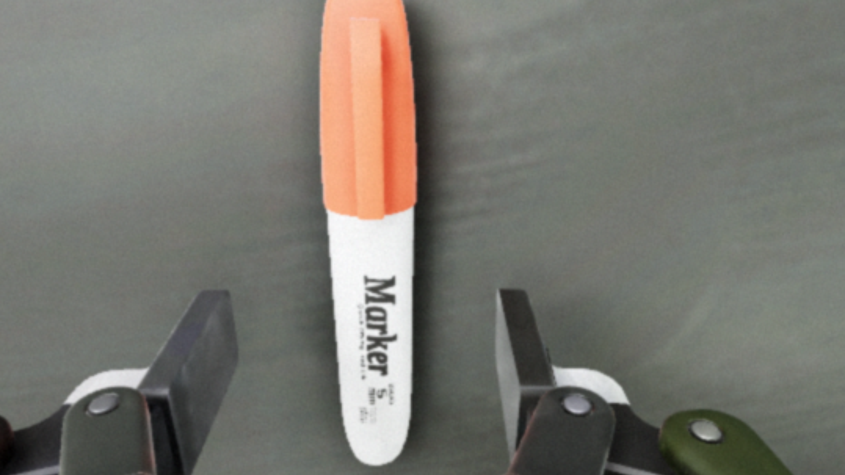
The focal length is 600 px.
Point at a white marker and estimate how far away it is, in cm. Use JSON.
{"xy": [361, 308], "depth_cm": 15.4}
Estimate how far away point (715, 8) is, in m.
0.140
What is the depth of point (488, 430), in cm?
19.3
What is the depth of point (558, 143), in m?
0.154
